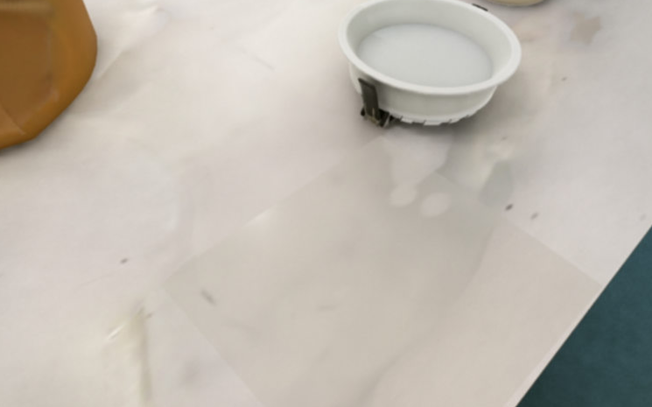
In camera coordinates, the transparent sheet at [458, 311] has a depth of 37.5 cm.
Ranking the white round light at [400, 41] and point [169, 181] by depth, the farther comes out as the white round light at [400, 41].
From the viewpoint of this photo, point [50, 91] is 49.6 cm away.
The distance between the camera and point [522, 210] comes out to 45.4 cm.
Point [35, 230] lies at roughly 42.1 cm from the camera.
From the lens, point [86, 231] is about 42.3 cm away.
From the transparent sheet at [458, 311] to the white round light at [400, 41] it is 28.6 cm.
The range from the camera to point [252, 74] is 56.7 cm.
